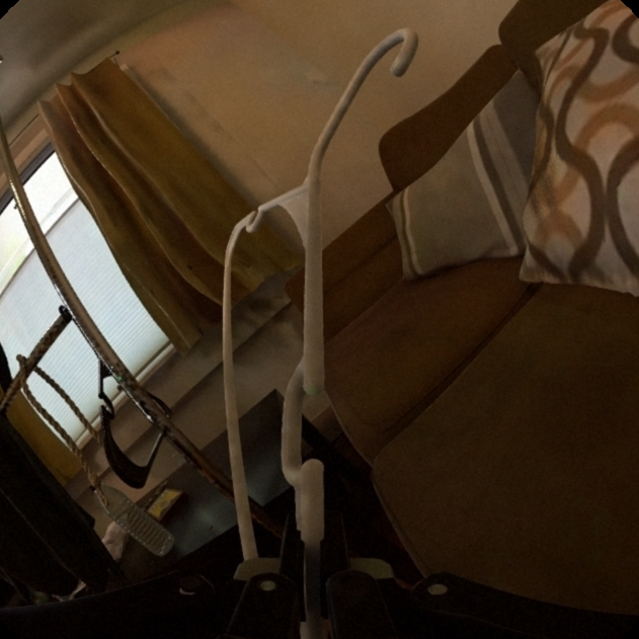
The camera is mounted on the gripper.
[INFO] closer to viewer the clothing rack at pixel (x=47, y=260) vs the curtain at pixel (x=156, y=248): clothing rack
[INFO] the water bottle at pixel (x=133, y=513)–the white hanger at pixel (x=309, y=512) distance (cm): 57.4
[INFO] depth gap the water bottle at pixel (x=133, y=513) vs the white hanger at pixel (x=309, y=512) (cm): 33.5
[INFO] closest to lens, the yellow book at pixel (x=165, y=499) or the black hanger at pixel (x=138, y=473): black hanger
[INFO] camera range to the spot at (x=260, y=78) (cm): 126.2
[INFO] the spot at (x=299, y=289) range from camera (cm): 106.3
